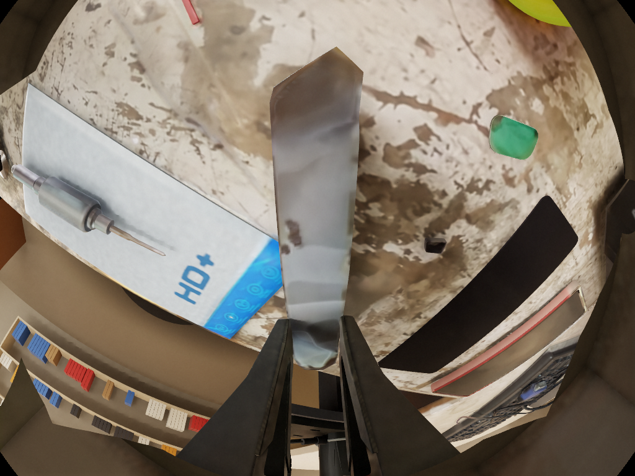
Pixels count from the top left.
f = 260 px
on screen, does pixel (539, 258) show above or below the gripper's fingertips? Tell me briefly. Pixel (539, 258) appears above the gripper's fingertips in the image.
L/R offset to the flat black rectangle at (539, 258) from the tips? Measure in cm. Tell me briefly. It comes to 14.4 centimetres to the right.
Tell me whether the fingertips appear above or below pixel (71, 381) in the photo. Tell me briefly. In the photo, the fingertips are above pixel (71, 381).
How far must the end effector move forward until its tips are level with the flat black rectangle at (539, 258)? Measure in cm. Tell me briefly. 3.1 centimetres or so.
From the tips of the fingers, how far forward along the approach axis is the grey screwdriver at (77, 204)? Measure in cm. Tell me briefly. Roughly 1.8 centimetres.
